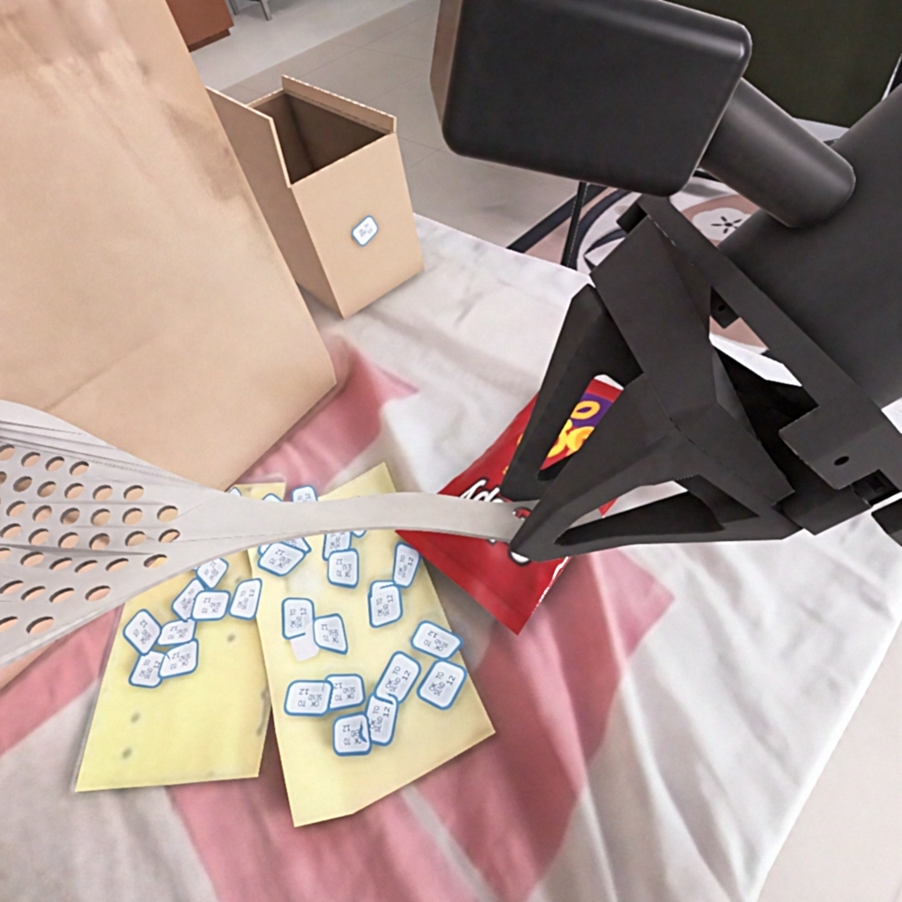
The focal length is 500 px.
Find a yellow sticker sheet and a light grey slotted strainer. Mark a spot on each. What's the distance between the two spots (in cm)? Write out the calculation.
Yellow sticker sheet: at (342, 707), depth: about 29.5 cm
Light grey slotted strainer: at (219, 516), depth: about 17.5 cm
Offset across the image: about 13.0 cm
Depth offset = 29.5 - 17.5 = 12.0 cm
Distance = sqrt(offset across the image^2 + depth offset^2) = sqrt(13.0^2 + 12.0^2) = 17.7 cm
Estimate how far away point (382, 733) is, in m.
0.283
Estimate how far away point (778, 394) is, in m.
0.148
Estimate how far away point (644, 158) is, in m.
0.077
